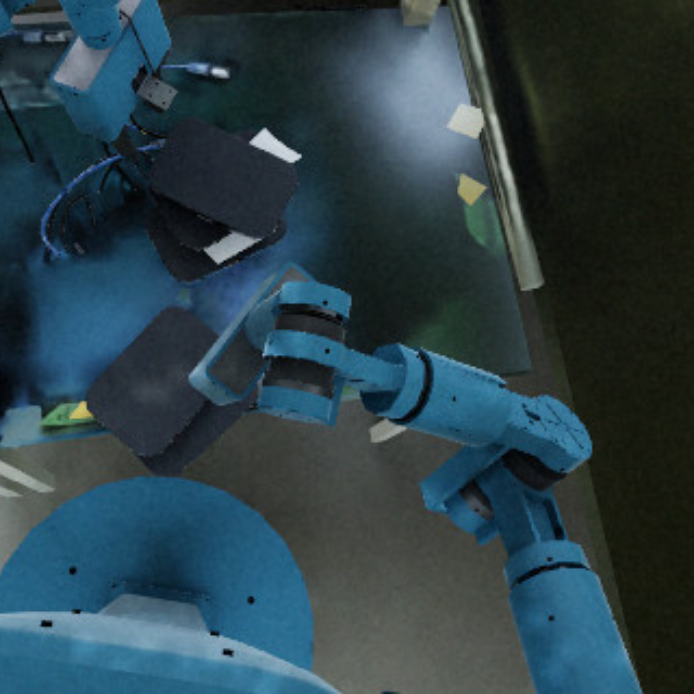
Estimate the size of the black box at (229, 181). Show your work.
Physical size ≈ 16.3 cm
Opposite edges: (160, 149), (284, 207)
Size in the image = √((284 - 160)² + (207 - 149)²) = 137 px
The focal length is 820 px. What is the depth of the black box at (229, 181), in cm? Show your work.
Depth = focal length × physical size / size in the image = 820 × 16.3 / 137 = 97.6 cm
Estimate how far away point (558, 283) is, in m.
1.16
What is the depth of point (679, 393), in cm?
115.2
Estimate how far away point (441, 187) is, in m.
1.13
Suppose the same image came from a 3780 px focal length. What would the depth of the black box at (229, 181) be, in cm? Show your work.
Depth = focal length × physical size / size in the image = 3780 × 16.3 / 137 = 449.7 cm
